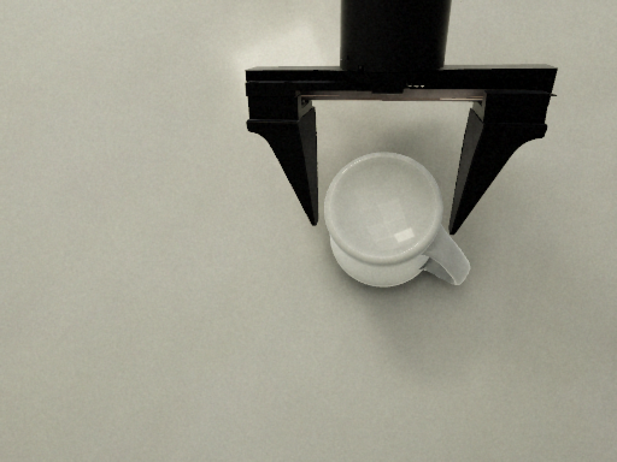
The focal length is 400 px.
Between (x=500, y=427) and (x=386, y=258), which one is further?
(x=500, y=427)

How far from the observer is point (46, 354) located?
356mm

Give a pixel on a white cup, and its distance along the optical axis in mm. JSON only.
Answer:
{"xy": [383, 243], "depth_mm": 224}

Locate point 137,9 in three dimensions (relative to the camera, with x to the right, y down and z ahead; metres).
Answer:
(-0.174, -0.227, 0.406)

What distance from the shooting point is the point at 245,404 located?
317mm

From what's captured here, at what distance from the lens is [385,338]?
0.308 meters

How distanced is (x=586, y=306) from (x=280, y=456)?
9.97 inches

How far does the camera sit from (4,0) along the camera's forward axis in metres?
0.441

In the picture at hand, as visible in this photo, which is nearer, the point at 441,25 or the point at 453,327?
the point at 441,25

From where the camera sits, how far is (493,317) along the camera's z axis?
297mm

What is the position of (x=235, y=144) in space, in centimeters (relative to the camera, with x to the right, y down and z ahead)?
(-6.6, -7.8, 36.0)

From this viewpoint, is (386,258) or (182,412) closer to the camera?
(386,258)

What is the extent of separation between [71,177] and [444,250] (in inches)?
13.77

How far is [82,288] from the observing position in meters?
0.361

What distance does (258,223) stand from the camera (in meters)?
0.343

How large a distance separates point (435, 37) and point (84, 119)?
1.138 ft

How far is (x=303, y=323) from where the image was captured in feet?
1.052

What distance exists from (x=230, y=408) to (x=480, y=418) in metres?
0.189
